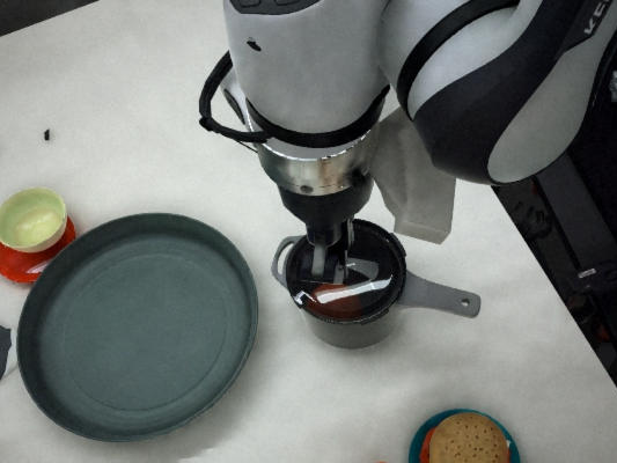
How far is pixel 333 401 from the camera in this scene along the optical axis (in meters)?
0.789

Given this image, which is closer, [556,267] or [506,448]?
[506,448]

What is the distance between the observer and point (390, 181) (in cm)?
55.2

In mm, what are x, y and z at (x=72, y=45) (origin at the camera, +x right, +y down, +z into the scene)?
(-310, -244, 1059)

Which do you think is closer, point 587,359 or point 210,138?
point 587,359

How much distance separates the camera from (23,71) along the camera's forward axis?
104.7 cm

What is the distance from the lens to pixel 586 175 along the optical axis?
870mm

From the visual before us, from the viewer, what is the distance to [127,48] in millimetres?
1045

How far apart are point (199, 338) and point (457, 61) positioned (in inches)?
19.20

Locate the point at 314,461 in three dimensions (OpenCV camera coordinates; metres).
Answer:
(0.006, 0.218, 0.763)

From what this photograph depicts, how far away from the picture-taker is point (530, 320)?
0.805 metres

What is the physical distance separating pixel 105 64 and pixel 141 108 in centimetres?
9.3

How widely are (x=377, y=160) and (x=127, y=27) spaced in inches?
24.33

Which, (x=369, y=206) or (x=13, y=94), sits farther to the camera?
(x=13, y=94)

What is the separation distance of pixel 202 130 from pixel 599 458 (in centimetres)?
56.5

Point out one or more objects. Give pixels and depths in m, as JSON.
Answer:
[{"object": "black pot", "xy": [424, 289], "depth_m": 0.753}, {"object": "pale yellow-green bowl", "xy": [44, 226], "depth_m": 0.919}]

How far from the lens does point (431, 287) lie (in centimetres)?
75.4

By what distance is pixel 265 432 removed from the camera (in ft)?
2.566
